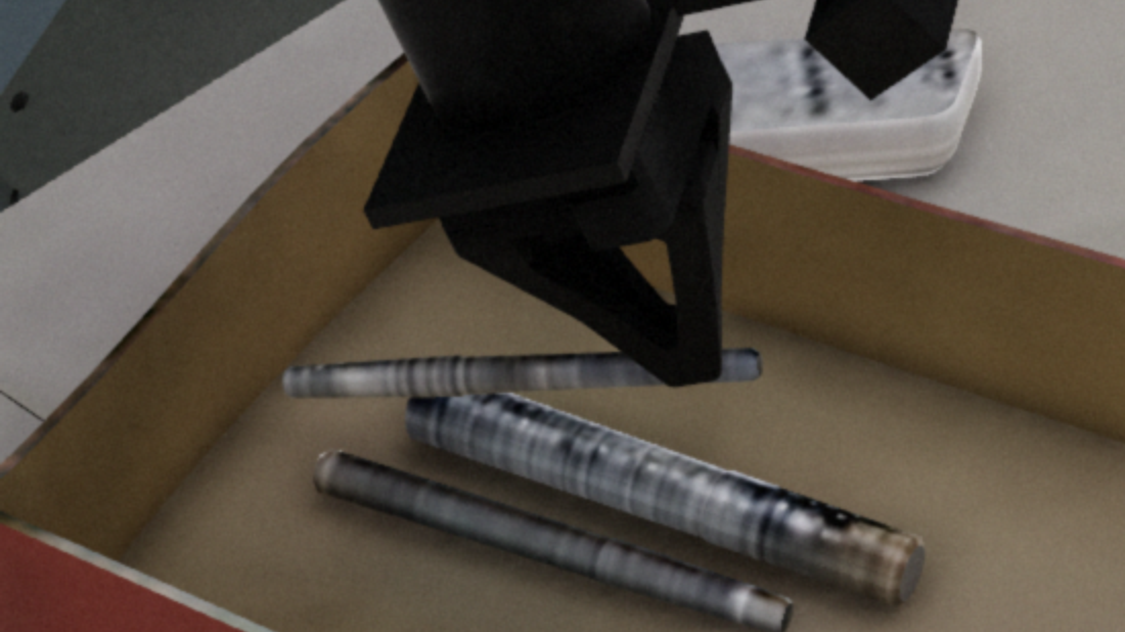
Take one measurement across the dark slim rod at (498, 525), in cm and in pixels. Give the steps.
Real size: about 14.2 cm
Opposite edges: (315, 466), (791, 620)
Size in the image = sqrt((791 - 315)^2 + (620 - 466)^2) = 500 px
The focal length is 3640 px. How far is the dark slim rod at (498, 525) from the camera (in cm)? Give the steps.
Depth = focal length * real size / size in the image = 3640 * 14.2 / 500 = 103.4 cm
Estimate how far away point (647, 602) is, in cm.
97.3
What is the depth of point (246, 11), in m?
1.766
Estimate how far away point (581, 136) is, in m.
0.834
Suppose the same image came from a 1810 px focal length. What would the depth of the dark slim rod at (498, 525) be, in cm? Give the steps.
Depth = focal length * real size / size in the image = 1810 * 14.2 / 500 = 51.4 cm
